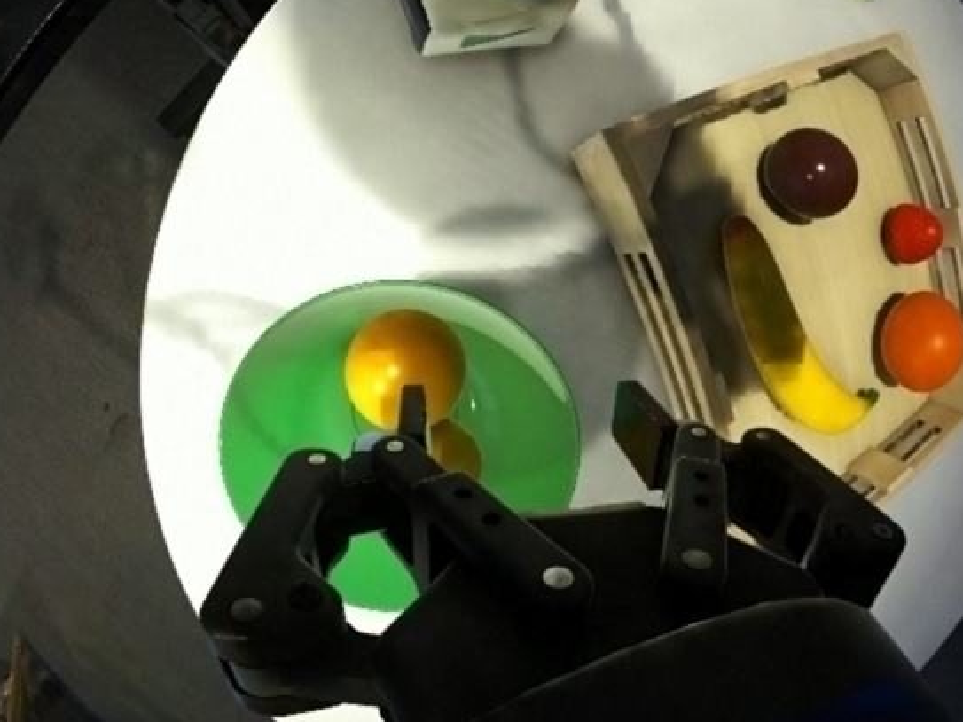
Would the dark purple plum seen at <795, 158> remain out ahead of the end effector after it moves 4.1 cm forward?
yes
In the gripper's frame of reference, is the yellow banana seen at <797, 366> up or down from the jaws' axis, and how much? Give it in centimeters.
The gripper should go 1.9 cm down.
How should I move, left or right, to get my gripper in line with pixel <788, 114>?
Right.
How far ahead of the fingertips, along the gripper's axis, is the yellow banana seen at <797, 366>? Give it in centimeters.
Still 6.2 cm.
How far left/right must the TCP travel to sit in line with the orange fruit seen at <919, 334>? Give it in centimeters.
My estimate is 28.9 cm to the right.
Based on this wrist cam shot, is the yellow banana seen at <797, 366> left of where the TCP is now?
no
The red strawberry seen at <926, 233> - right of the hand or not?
yes
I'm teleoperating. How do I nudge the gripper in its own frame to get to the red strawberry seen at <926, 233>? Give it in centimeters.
You'd move 30.8 cm to the right, 6.9 cm up and 7.0 cm forward.
